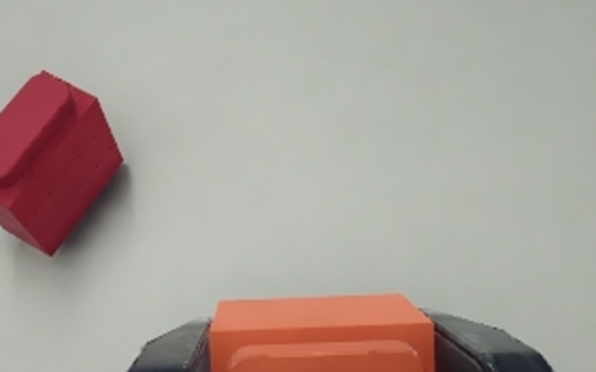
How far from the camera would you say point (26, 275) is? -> About 15.2 cm.
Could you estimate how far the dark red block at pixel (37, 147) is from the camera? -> About 13.2 cm.
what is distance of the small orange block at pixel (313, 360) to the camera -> About 8.5 cm.
